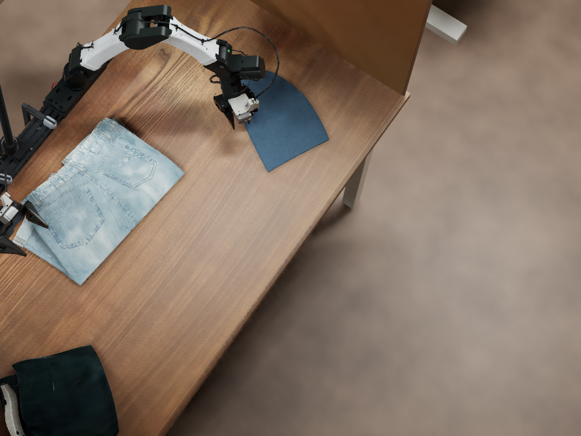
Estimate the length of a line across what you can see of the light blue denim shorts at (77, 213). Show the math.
Physical size ≈ 43.0 cm
Opposite edges: (38, 256), (144, 142)
Size in pixels = √((144 − 38)² + (256 − 142)²) = 156 px
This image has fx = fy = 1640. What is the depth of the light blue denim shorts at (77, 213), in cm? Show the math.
Depth = focal length × physical size ÷ size in pixels = 1640 × 43.0 ÷ 156 = 452.1 cm
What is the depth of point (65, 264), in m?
4.38
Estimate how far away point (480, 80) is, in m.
5.59
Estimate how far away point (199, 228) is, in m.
4.48
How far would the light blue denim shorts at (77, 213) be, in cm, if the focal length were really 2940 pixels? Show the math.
Depth = focal length × physical size ÷ size in pixels = 2940 × 43.0 ÷ 156 = 810.4 cm
